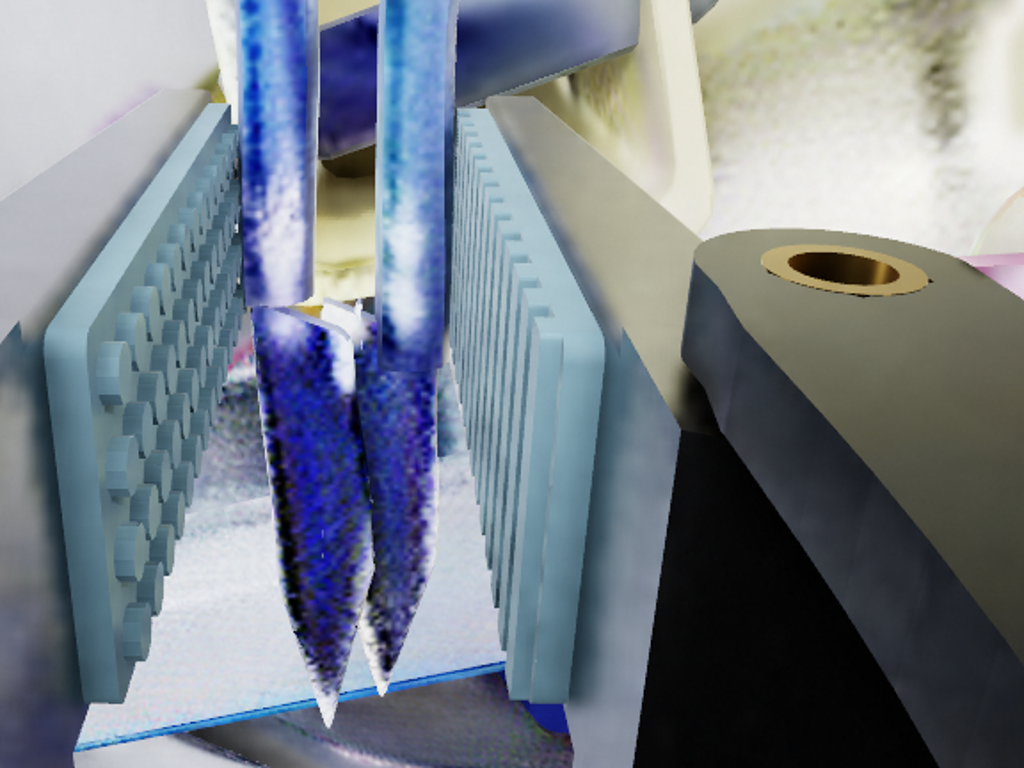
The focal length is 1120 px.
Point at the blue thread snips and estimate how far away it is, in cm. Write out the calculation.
Pixel: (322, 374)
Endpoints: (254, 363), (445, 363)
Span in the image = 445 - 254 = 191 px
Real span ≈ 1.9 cm
Distance from the camera = focal length * real span / span in the image = 1120 * 1.9 / 191 = 11.1 cm
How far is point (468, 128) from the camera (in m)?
0.097
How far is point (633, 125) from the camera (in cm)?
22.4
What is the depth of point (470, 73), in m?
0.213
